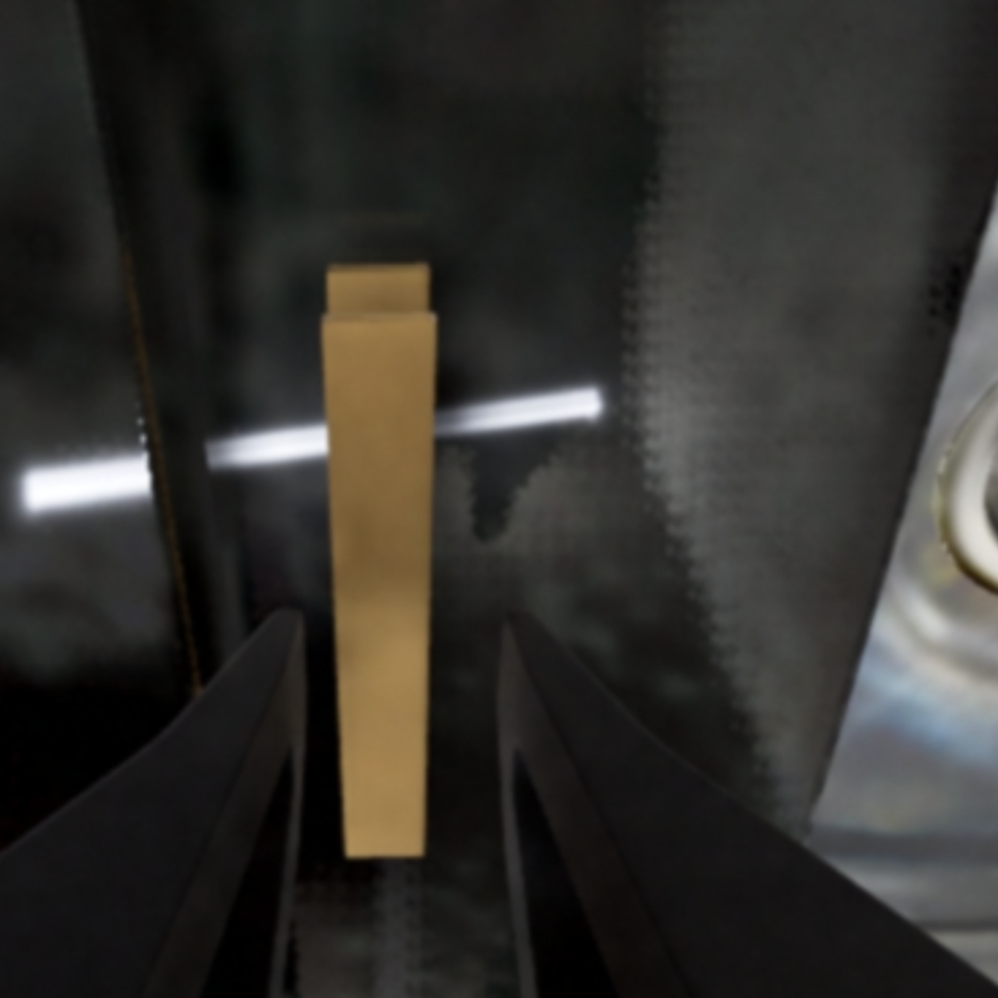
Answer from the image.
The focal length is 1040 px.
- the clothespin aperture needed: 1.0 centimeters
